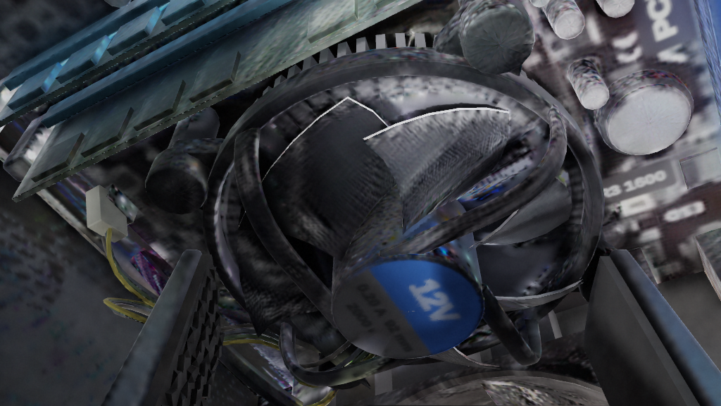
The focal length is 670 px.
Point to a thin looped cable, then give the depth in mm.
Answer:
(108, 213), 176 mm

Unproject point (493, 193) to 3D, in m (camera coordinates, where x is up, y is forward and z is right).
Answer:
(0.002, 0.156, 0.031)

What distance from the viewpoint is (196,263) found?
0.14m

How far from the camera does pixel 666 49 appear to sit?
6.23 inches

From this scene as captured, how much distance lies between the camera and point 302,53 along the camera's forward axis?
0.12 metres

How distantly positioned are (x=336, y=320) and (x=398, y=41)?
0.06m

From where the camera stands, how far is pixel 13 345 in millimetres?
171

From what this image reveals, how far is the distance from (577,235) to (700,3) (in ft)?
0.19

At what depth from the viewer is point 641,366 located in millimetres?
122

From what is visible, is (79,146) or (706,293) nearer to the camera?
(79,146)

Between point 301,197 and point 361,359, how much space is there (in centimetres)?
4.4

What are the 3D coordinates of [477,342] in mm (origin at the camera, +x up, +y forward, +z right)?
(-38, 184, 32)

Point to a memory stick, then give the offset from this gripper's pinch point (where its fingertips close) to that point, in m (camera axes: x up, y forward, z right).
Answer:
(47, 82), offset (0.047, -0.003, -0.077)

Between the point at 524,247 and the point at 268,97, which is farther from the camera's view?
the point at 524,247

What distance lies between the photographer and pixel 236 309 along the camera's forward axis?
0.716 ft

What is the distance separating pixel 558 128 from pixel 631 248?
0.09m

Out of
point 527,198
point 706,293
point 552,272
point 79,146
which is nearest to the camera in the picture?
point 527,198

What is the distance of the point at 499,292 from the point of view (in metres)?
0.18

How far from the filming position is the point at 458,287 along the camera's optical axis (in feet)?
0.45
